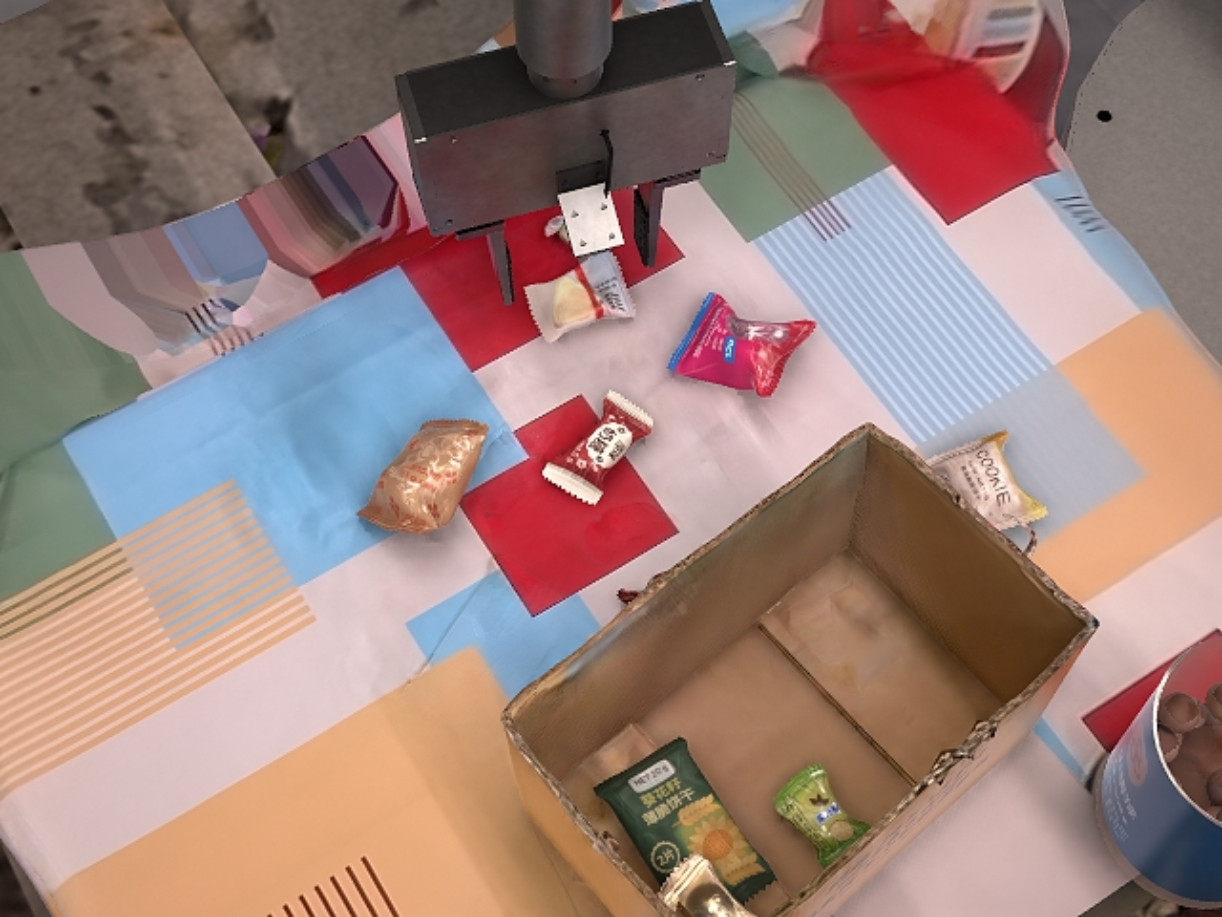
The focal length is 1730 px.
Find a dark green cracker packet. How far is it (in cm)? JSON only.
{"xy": [661, 809], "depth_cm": 89.2}
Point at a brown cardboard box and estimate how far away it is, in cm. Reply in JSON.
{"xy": [791, 633], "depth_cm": 94.6}
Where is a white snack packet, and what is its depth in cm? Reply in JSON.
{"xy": [589, 285], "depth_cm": 105.6}
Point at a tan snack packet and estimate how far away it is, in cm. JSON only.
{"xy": [419, 474], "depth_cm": 96.3}
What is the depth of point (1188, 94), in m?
1.281
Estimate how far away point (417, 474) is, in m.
0.964
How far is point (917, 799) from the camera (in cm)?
77.4
